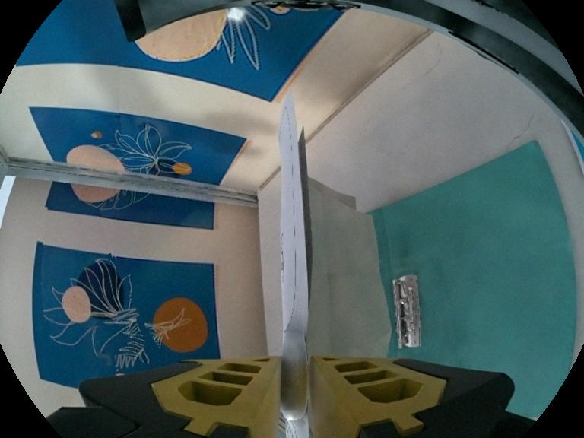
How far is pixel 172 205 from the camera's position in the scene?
2.033 feet

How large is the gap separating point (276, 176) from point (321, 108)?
258mm

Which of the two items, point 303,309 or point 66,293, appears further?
point 66,293

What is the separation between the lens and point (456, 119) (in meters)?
0.208

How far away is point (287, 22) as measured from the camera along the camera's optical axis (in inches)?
9.37

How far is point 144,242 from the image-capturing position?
0.536m

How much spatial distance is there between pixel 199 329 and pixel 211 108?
0.576 meters

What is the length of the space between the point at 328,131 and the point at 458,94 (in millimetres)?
283

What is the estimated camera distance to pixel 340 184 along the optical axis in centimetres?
39.7

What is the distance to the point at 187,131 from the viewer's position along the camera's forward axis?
442mm

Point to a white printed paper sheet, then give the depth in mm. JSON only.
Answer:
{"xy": [299, 296], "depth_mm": 88}

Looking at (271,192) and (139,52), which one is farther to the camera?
(271,192)

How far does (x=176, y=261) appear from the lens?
1.878 ft

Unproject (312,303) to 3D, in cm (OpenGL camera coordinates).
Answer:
(1.5, -6.1, -15.0)

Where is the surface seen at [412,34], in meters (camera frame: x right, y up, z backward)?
(0.208, 0.318, -0.240)

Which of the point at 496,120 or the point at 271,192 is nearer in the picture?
the point at 496,120

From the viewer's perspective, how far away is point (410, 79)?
0.878 ft

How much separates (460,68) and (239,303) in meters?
0.761
